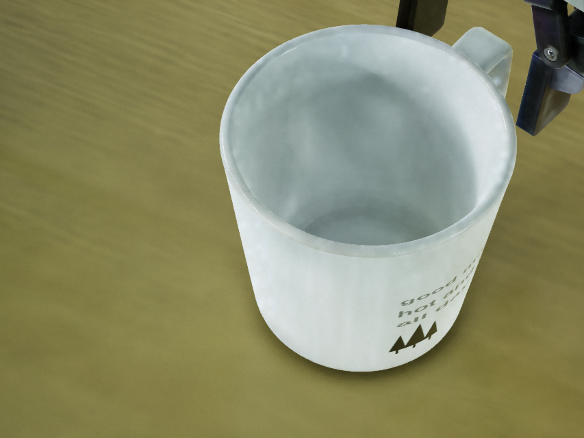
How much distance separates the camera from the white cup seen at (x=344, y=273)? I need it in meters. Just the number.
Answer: 0.625
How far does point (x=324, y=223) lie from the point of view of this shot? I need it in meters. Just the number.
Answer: 0.719
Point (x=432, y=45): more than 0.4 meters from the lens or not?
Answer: Yes
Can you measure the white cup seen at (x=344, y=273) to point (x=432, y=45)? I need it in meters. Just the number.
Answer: 0.090
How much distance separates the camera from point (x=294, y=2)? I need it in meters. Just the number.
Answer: 0.796
